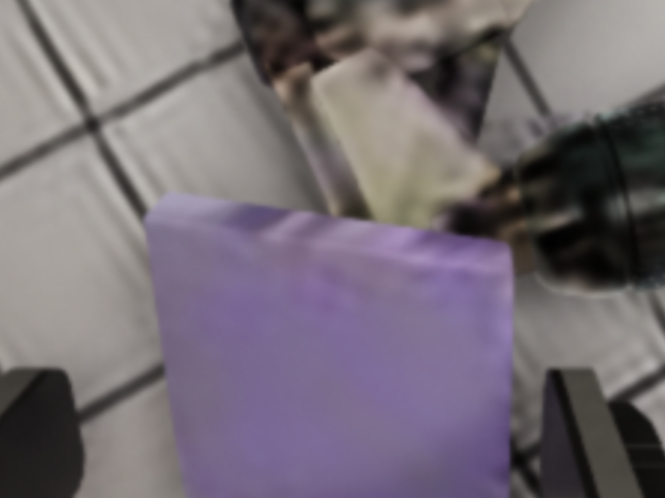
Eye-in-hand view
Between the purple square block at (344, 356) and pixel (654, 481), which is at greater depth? The purple square block at (344, 356)
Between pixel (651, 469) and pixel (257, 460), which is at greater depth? Pixel (257, 460)
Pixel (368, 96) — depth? 13 cm
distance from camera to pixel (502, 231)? 13 cm
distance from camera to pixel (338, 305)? 12 cm
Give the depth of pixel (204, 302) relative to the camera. 12 cm
